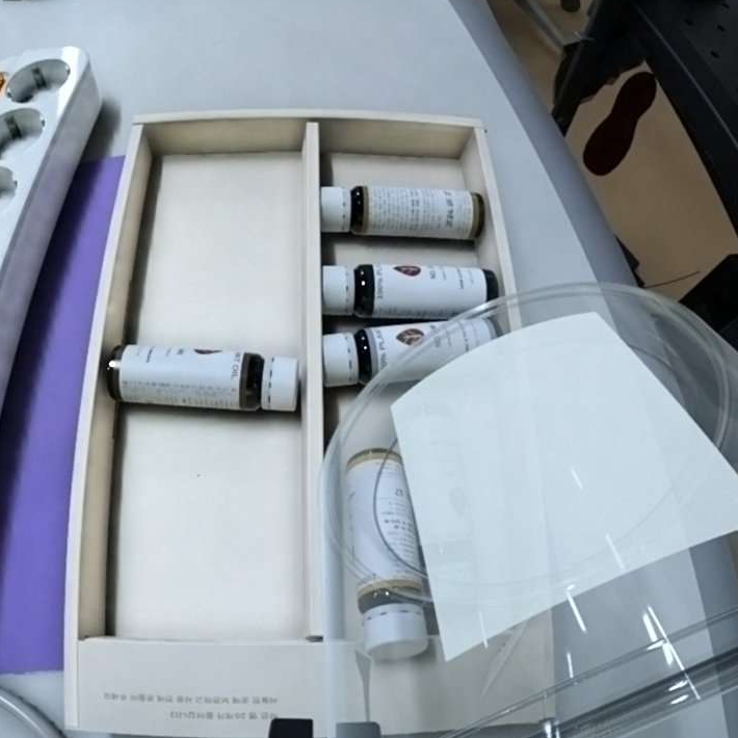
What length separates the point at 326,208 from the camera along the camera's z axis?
283 millimetres

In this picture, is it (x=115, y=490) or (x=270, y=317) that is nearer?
(x=115, y=490)

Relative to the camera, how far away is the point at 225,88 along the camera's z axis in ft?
1.13

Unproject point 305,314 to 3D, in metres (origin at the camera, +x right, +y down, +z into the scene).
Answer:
(-0.027, -0.023, 0.265)

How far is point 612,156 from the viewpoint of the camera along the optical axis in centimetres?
48.5

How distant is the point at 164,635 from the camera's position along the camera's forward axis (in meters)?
0.22

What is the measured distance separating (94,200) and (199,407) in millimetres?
136

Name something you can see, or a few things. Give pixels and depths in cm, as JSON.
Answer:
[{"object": "clear plastic container", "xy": [737, 591], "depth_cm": 4.8}]

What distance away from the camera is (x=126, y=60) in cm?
35.1

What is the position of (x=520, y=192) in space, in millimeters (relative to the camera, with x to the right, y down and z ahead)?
(85, -100, 337)

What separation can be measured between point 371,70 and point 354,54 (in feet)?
0.06

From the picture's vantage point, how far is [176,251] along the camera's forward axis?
0.29 m

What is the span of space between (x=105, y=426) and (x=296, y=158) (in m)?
0.17

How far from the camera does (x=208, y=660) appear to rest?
0.646ft

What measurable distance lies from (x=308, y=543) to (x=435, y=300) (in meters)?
0.12

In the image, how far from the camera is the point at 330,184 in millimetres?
315
